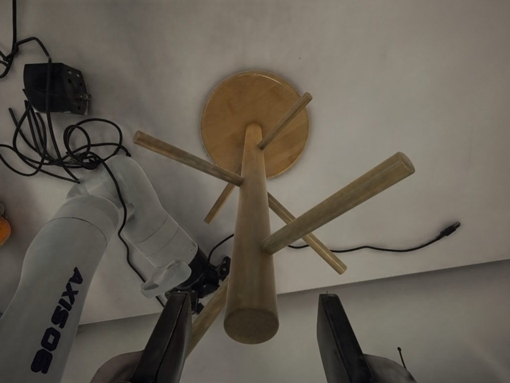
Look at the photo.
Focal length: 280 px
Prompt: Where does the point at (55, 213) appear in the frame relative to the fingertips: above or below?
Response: above

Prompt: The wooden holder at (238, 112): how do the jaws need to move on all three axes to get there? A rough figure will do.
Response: 0.02 m to the left, 0.07 m up, 0.32 m forward

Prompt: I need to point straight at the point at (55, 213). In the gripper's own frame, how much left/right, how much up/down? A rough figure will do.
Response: 0.23 m to the left, 0.04 m down

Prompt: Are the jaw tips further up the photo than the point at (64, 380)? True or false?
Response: true

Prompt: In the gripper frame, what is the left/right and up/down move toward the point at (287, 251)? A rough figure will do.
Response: 0.06 m to the right, 0.19 m down

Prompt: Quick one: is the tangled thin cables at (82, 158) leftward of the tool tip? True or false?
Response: true

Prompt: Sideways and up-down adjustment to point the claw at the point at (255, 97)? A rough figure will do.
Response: 0.00 m to the right, 0.09 m up

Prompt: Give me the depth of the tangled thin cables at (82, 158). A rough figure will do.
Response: 0.39 m

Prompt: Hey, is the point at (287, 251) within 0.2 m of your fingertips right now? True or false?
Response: false

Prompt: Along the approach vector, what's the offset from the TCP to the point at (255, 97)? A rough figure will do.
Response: 0.32 m

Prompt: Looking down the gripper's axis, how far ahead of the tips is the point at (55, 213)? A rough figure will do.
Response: 0.21 m

